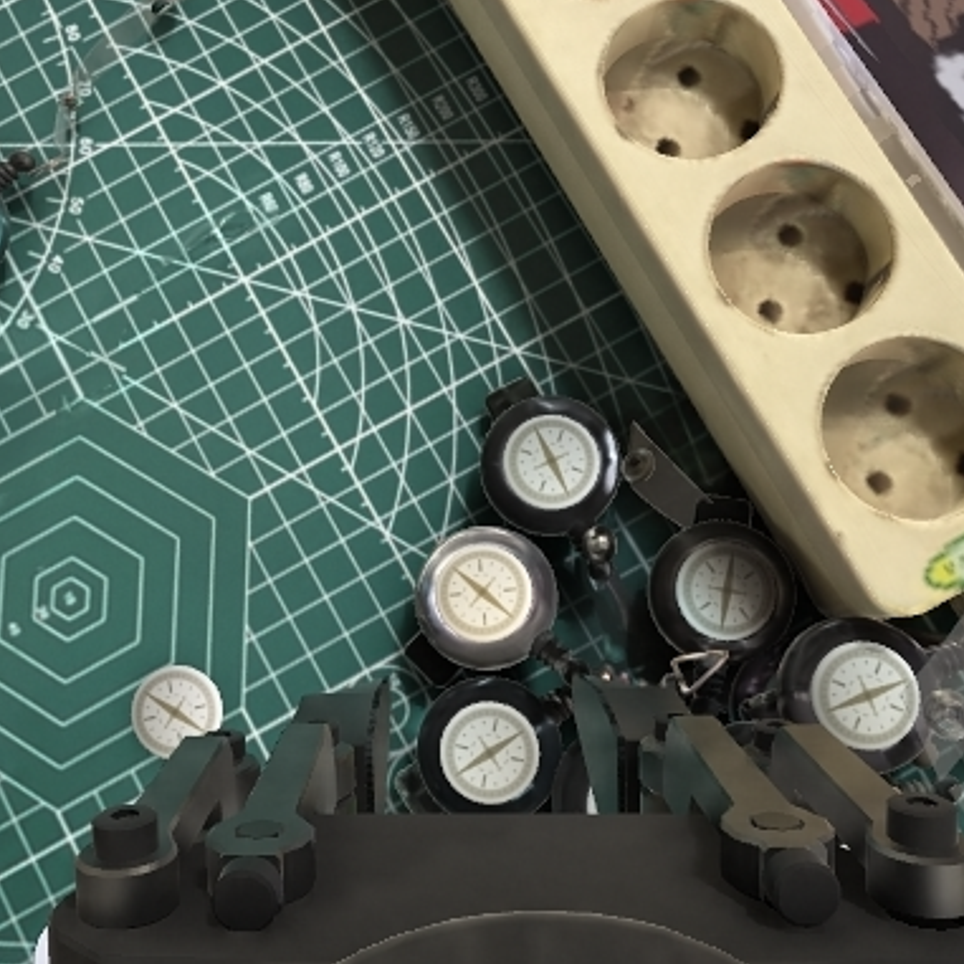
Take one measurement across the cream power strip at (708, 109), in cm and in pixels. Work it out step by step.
Actual size ≈ 6.3 cm
Edges: (567, 195), (811, 48)
Size in pixels = √((811 − 567)² + (195 − 48)²) = 285 px
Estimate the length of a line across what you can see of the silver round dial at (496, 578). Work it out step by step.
Actual size ≈ 3.2 cm
Edges: (495, 526), (498, 667)
Size in pixels = √((498 − 495)² + (667 − 526)²) = 141 px
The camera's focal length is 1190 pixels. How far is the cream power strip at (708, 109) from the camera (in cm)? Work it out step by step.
Depth = focal length × actual size / size in pixels = 1190 × 6.3 / 285 = 26.3 cm
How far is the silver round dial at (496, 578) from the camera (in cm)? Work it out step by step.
Depth = focal length × actual size / size in pixels = 1190 × 3.2 / 141 = 27.0 cm
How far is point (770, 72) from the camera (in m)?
0.266
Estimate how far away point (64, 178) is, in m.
0.309
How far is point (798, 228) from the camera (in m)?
0.271
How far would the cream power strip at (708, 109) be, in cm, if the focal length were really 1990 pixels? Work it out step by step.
Depth = focal length × actual size / size in pixels = 1990 × 6.3 / 285 = 44.0 cm
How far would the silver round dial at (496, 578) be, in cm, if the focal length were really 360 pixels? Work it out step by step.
Depth = focal length × actual size / size in pixels = 360 × 3.2 / 141 = 8.2 cm
